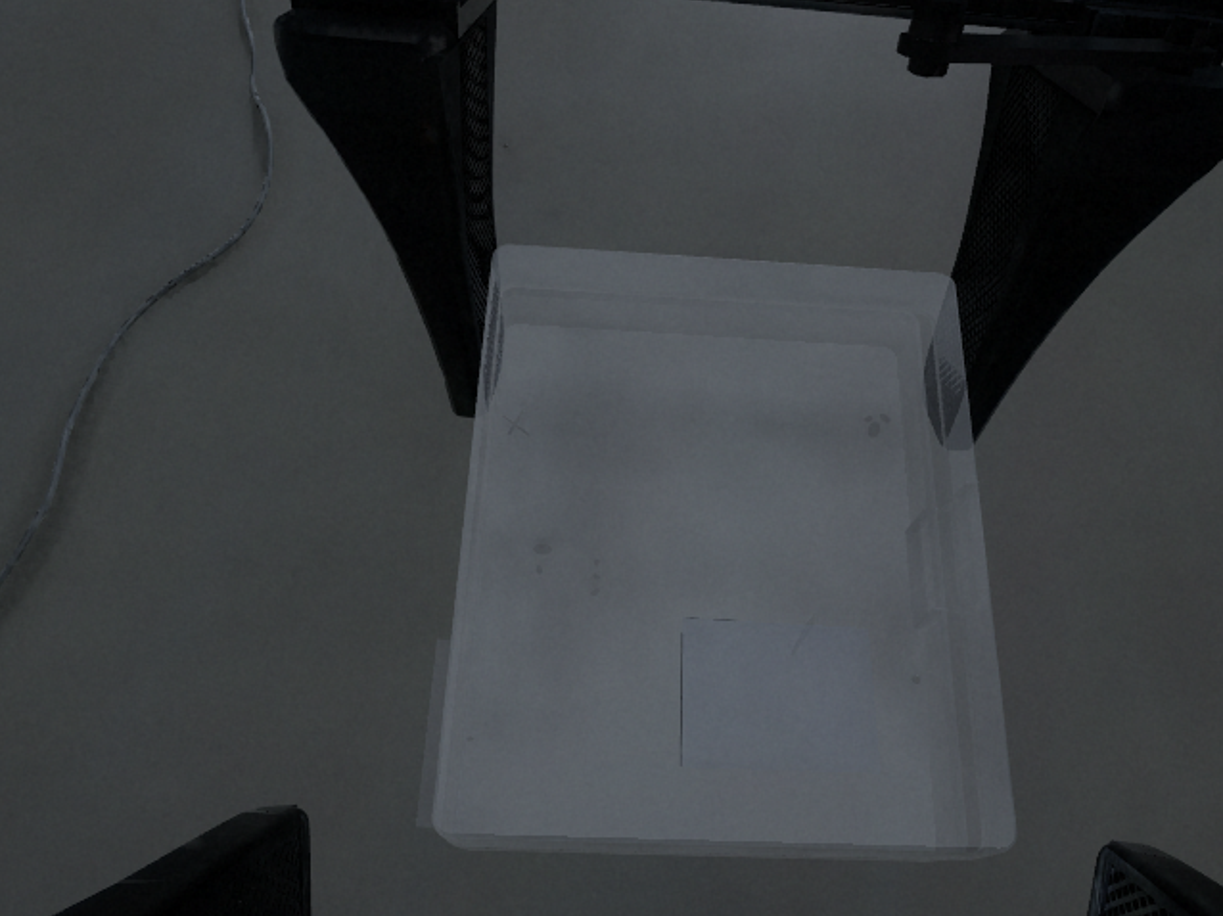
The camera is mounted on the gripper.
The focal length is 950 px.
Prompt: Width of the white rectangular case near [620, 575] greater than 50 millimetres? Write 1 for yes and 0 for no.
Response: 1

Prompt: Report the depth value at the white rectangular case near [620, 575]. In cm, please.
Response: 16 centimetres

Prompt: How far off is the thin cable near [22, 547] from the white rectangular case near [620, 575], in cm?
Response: 19 centimetres

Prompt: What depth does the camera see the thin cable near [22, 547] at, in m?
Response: 0.25 metres

